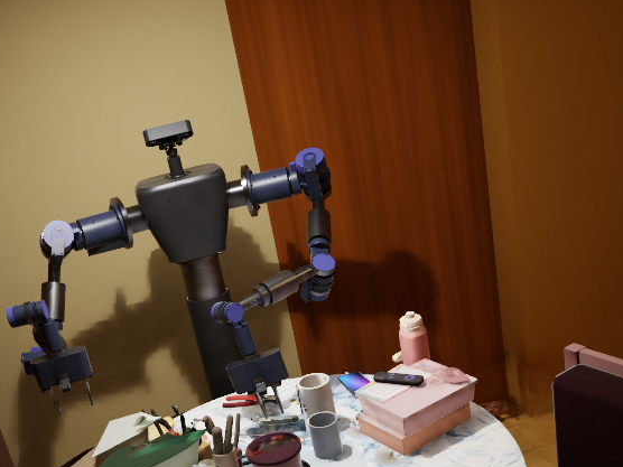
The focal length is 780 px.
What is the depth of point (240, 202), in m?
2.589
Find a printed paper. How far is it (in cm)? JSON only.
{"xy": [377, 393], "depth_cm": 210.1}
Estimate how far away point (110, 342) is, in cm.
319.6
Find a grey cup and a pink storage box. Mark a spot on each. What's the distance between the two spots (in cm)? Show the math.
Grey cup: at (319, 422), depth: about 212.2 cm
Pink storage box: at (419, 409), depth: about 198.5 cm
Difference in the image plane: about 24.5 cm
Depth difference = 212.2 - 198.5 = 13.7 cm
Total distance = sqrt(difference in the image plane^2 + depth difference^2) = sqrt(24.5^2 + 13.7^2) = 28.1 cm
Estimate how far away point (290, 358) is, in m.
3.326
